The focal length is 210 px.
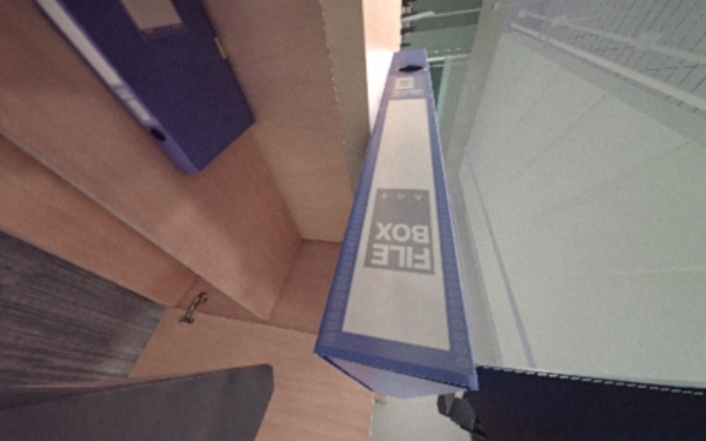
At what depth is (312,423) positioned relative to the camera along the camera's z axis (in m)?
0.56

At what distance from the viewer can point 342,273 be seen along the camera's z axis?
0.209ft

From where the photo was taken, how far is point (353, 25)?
0.09m

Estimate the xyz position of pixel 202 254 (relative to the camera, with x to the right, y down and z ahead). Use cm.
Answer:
(-34.2, 7.7, 46.8)

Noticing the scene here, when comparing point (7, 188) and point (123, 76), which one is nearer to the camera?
point (123, 76)

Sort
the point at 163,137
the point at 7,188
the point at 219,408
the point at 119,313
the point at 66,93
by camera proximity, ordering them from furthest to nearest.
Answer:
the point at 119,313 → the point at 7,188 → the point at 163,137 → the point at 66,93 → the point at 219,408

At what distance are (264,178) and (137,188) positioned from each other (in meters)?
0.34

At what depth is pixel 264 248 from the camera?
68.5 cm

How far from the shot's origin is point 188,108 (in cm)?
38.2

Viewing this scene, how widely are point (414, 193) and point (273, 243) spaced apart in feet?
2.39

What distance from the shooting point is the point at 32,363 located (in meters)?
0.54

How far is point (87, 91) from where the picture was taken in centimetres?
28.5

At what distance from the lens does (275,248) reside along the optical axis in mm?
747

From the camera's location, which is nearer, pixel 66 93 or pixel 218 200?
pixel 66 93

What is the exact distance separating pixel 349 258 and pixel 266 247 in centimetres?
70.1

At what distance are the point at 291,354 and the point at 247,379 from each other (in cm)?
72.0

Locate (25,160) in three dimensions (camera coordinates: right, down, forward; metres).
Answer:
(-0.742, -0.136, 0.467)
